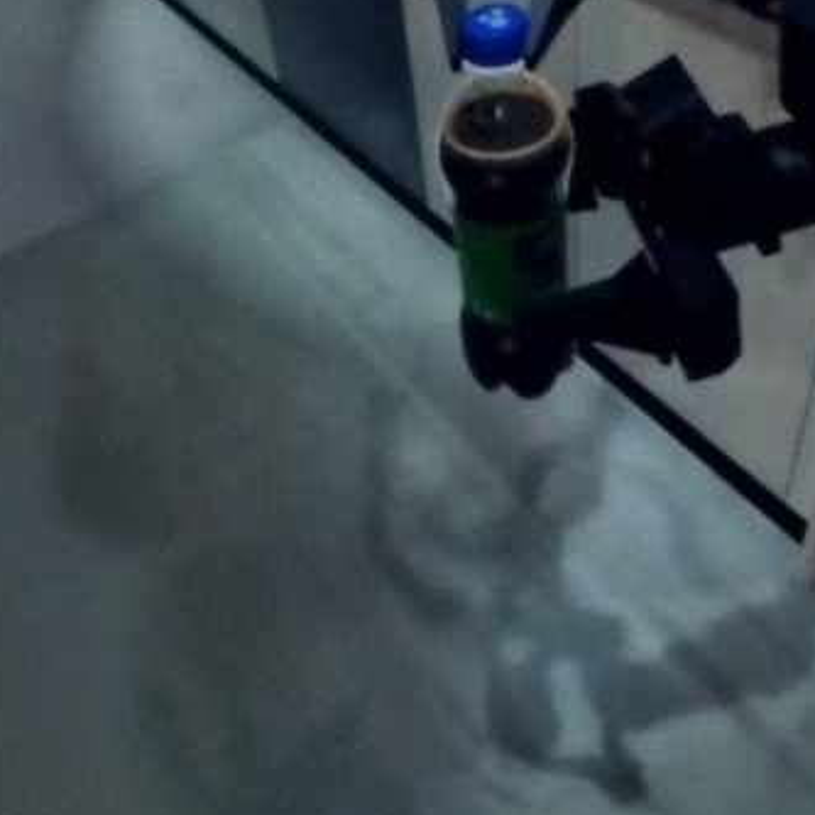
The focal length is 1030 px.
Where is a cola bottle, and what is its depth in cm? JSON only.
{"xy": [502, 219], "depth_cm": 50.2}
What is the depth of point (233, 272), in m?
2.068
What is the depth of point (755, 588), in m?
1.412
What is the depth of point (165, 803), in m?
1.330
